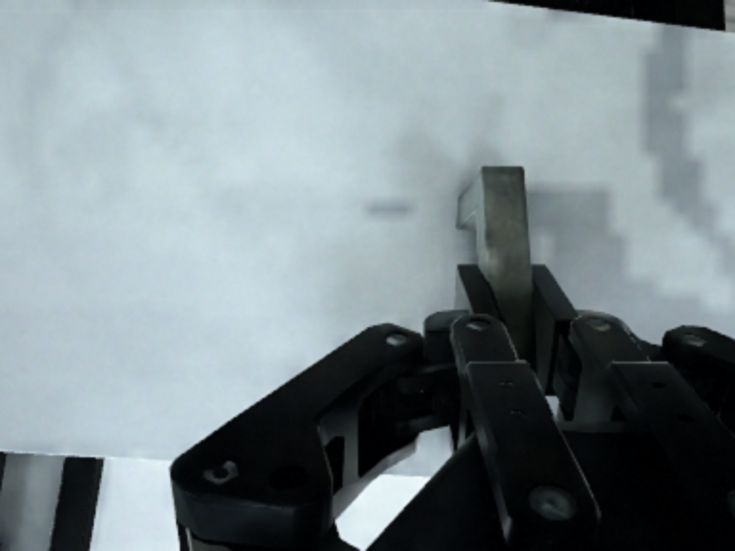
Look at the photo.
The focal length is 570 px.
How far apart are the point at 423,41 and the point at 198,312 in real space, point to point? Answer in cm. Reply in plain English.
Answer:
About 12 cm apart.
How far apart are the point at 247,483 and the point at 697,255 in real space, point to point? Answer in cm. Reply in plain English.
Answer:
About 17 cm apart.
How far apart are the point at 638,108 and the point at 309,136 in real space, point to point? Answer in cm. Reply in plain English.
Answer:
About 12 cm apart.
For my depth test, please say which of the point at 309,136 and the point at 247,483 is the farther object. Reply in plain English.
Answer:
Looks like the point at 309,136.
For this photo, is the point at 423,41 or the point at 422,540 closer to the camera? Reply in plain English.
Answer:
The nearer one is the point at 422,540.
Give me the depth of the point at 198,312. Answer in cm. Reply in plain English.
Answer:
Estimated at 18 cm.
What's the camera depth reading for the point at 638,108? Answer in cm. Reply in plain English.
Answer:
20 cm from the camera.
